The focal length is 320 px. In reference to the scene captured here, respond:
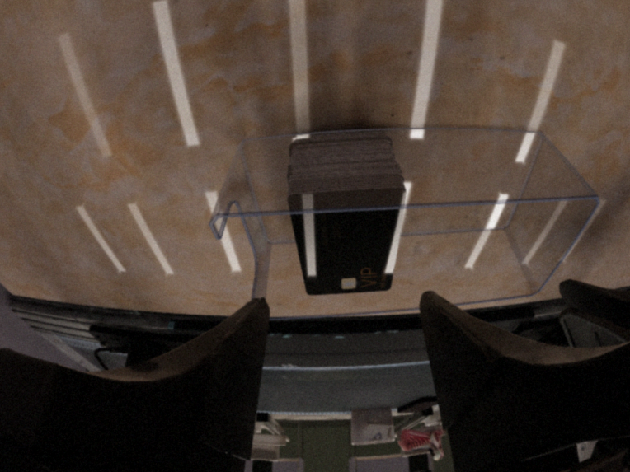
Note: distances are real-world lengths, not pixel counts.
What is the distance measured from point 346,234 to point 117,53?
0.16 meters

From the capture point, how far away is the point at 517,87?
14.3 cm

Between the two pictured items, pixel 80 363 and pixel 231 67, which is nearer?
pixel 231 67

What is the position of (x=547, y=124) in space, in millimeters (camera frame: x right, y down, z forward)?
(148, -71, 158)

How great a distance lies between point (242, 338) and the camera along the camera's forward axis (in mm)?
109

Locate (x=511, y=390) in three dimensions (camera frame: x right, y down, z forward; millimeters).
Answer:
(46, 36, 59)

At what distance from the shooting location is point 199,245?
9.65 inches

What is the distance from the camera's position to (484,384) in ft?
0.23

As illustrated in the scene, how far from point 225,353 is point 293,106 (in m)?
0.13

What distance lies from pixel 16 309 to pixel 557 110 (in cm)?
73.2

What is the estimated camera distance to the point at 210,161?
18.5 cm

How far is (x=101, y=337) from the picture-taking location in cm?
37.8

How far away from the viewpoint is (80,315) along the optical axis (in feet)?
1.20

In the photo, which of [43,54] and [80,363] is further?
[80,363]

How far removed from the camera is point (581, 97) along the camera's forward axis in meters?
0.14

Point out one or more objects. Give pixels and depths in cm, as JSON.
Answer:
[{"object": "clear plastic box", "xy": [468, 216], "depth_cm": 21.7}]

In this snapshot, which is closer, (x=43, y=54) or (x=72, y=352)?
(x=43, y=54)

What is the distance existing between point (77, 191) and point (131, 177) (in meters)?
0.06
